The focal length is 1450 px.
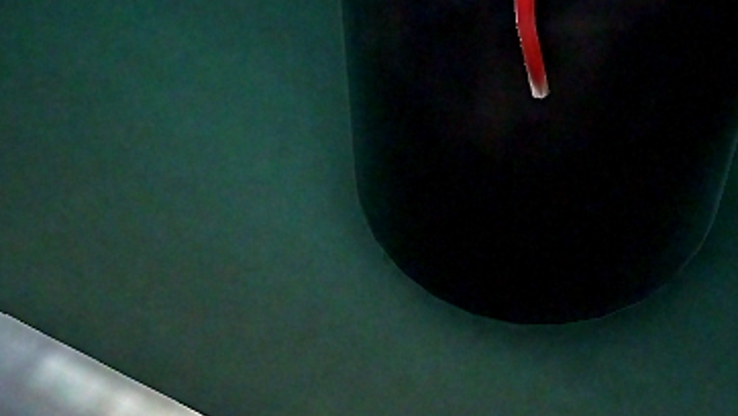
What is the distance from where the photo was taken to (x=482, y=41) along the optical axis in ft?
0.58

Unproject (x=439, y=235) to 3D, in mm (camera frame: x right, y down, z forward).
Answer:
(11, 4, 222)

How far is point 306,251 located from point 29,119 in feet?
0.19

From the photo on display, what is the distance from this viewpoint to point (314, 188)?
25.5 cm

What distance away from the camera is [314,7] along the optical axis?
27.7 centimetres

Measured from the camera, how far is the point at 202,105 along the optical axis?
26.6 centimetres

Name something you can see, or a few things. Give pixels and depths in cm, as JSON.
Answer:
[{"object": "black cylinder", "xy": [471, 129], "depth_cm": 19.4}]

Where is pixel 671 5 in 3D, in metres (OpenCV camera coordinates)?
(0.036, -0.024, 0.171)

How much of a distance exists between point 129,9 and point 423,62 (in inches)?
4.16

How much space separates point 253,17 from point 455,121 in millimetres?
91

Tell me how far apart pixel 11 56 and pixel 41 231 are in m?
0.04

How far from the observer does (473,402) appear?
232 mm

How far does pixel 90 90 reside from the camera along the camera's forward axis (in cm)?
26.9

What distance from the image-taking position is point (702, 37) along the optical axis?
17.9 cm

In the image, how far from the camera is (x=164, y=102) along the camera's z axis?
266 mm
